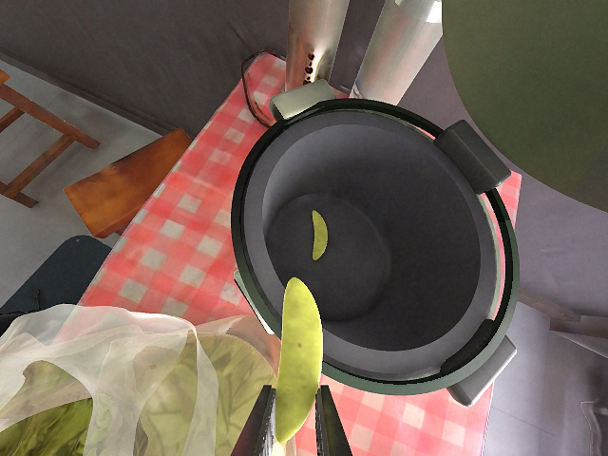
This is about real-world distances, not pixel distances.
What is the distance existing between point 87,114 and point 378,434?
1.849 metres

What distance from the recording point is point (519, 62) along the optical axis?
0.171m

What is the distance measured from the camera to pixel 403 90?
41.2cm

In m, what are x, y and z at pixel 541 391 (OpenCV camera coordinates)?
(1.219, 0.843, 1.163)

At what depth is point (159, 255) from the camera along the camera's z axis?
406mm

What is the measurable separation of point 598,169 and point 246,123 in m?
0.518

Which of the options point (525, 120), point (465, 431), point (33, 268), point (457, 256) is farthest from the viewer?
point (33, 268)

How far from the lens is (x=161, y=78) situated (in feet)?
2.790

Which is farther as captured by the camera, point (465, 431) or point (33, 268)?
point (33, 268)

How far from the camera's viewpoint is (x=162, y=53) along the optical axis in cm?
73.4

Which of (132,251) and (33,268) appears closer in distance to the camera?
(132,251)

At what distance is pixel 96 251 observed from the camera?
83.2 centimetres

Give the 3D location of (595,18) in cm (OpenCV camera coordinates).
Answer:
(16.6, -12.0, 12.9)

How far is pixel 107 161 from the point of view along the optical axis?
1.189 m

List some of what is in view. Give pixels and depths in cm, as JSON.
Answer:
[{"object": "green pea pod", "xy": [301, 366], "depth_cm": 13.0}, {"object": "cooking pot", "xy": [413, 207], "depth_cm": 31.9}, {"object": "wooden stool", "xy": [52, 121], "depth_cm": 101.0}]

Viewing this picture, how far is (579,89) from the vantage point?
0.152 meters

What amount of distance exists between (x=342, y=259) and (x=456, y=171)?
21.1 cm

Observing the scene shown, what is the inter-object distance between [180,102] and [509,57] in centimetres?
108.4
